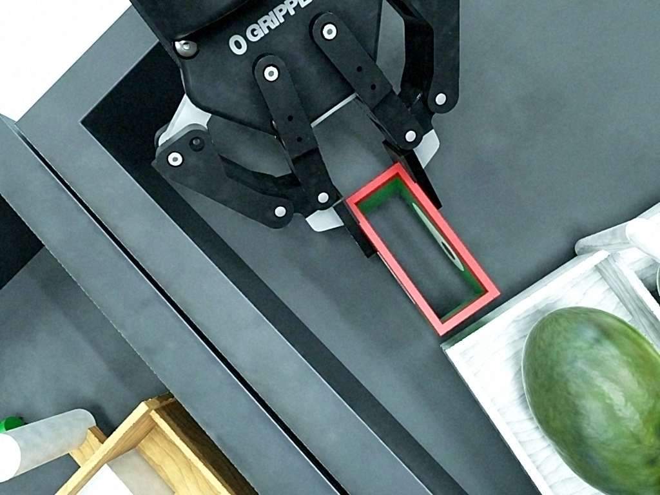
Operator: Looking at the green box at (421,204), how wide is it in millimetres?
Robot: Just about 33 millimetres.
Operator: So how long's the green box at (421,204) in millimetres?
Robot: I'd put the green box at (421,204) at 74 millimetres.
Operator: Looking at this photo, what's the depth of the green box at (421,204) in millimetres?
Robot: It's 235 millimetres away.
